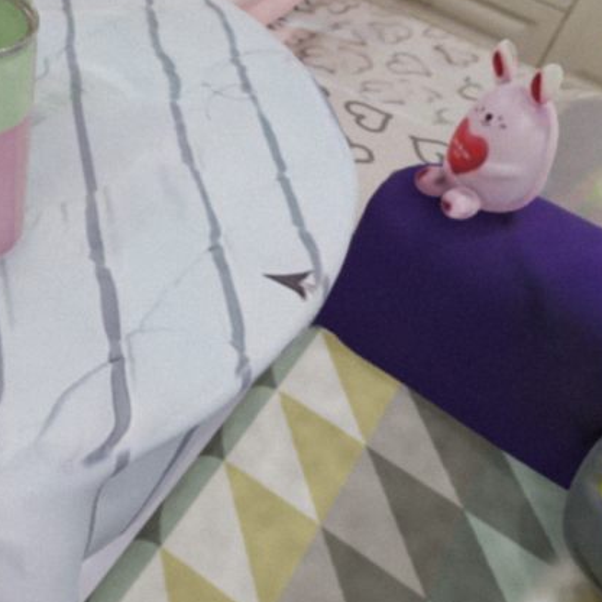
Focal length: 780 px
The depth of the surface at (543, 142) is 75.9 centimetres.
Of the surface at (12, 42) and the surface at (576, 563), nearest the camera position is the surface at (12, 42).
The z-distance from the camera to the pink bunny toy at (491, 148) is 76.4 centimetres.
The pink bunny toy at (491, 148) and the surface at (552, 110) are 6.6 centimetres apart.
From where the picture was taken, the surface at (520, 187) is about 77.9 centimetres away.
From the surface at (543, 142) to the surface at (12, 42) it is 54.4 centimetres.
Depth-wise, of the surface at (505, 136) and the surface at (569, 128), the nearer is the surface at (505, 136).
